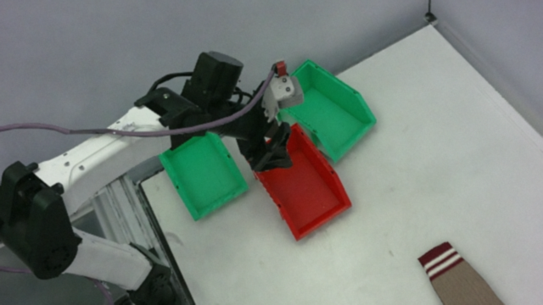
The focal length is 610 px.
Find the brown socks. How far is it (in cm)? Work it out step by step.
Location: (448, 268)
Endpoints: (440, 299), (475, 270)
Size in the image = sqrt((475 - 440)^2 + (299 - 270)^2) = 45 px
True size ≈ 7.6 cm
Depth = focal length * true size / size in the image = 610 * 7.6 / 45 = 103.0 cm
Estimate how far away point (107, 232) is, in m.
1.196
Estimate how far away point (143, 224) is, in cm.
119.6
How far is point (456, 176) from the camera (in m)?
1.116
